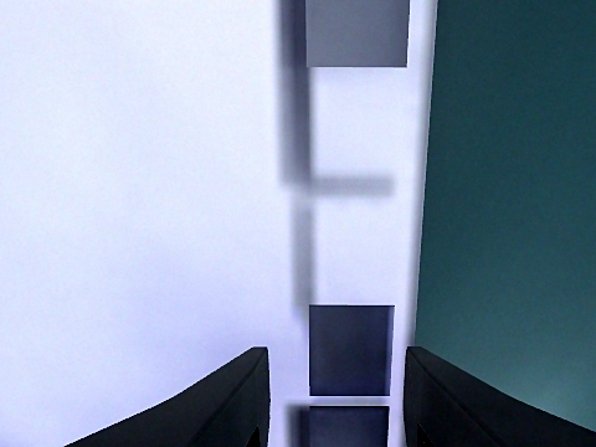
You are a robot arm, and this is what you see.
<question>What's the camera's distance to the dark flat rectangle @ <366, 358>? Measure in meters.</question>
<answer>0.103 meters from the camera.</answer>
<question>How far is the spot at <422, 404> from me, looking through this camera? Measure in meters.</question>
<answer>The spot at <422, 404> sits about 0.077 meters away.</answer>
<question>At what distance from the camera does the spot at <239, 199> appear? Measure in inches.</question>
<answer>Close to 3.7 inches.</answer>
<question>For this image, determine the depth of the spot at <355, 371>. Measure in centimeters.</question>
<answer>Around 10.4 centimeters.</answer>
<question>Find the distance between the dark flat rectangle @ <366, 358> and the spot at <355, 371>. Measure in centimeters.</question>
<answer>The distance is about 0.4 centimeters.</answer>
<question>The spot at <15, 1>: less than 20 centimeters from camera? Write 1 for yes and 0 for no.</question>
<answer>1</answer>
